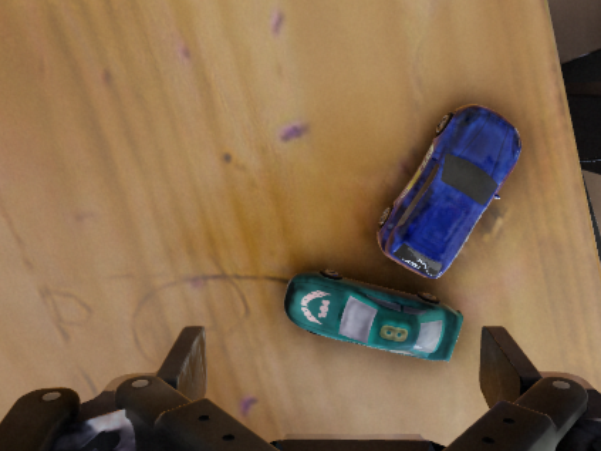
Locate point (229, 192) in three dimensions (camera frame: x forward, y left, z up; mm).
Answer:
(232, 28, 13)

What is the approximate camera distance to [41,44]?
218 millimetres

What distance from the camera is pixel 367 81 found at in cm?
22.3

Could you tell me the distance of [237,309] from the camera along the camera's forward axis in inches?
9.55

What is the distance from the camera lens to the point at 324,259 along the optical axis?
0.238m

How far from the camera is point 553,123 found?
227 mm

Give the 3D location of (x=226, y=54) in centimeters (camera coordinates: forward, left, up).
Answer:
(22.0, 2.8, 6.4)

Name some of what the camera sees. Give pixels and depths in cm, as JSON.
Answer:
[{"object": "blue toy car", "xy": [445, 179], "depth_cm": 20.8}, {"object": "teal toy car", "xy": [311, 305], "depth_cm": 22.9}]

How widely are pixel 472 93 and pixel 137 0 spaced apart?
0.429 feet

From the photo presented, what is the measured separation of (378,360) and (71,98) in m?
0.161

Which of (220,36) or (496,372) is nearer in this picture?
(496,372)

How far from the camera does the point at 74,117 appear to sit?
22.4cm

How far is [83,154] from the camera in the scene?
228mm

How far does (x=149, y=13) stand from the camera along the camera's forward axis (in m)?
0.216

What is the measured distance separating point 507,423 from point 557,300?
14.4cm

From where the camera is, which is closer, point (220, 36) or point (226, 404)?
point (220, 36)

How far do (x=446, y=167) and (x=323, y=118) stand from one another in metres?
0.051
